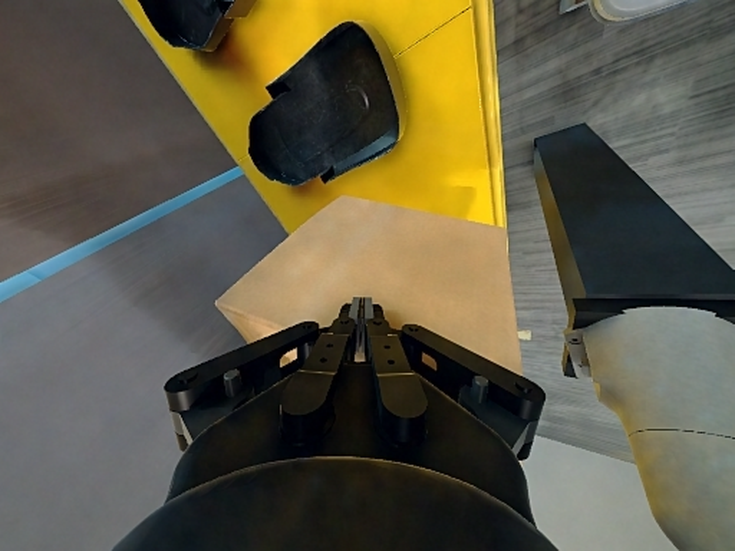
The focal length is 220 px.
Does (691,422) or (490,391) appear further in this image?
(691,422)

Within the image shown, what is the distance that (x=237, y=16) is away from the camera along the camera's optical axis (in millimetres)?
273

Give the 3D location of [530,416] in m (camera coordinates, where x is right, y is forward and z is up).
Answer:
(0.051, 0.068, -0.044)

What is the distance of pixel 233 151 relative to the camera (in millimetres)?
469

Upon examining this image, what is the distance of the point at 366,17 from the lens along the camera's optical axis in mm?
252

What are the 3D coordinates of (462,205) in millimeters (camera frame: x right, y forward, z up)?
(158, 356, 115)

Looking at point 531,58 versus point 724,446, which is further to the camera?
point 531,58

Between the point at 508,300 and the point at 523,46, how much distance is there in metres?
1.00

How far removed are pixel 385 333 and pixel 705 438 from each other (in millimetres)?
345

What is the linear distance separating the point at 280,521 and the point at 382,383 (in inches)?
1.73

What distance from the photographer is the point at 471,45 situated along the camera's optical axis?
23.5 centimetres

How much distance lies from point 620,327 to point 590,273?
0.301ft

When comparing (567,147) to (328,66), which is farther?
(567,147)

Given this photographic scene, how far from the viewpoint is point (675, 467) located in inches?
8.06

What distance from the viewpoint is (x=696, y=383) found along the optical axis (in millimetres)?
225

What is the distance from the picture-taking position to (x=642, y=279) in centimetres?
30.7

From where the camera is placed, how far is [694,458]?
0.20 m

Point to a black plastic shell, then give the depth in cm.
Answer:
[339, 88], 30.3 cm
